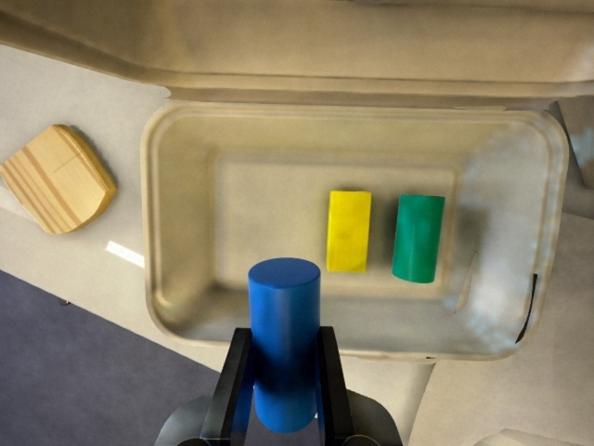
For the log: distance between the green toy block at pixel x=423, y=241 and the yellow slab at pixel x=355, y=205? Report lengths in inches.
1.9 inches
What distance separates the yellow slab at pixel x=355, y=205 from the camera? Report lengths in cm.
16.4 centimetres
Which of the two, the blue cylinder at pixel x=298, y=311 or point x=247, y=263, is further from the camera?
point x=247, y=263
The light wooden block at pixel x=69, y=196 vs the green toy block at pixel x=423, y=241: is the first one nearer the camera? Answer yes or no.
no
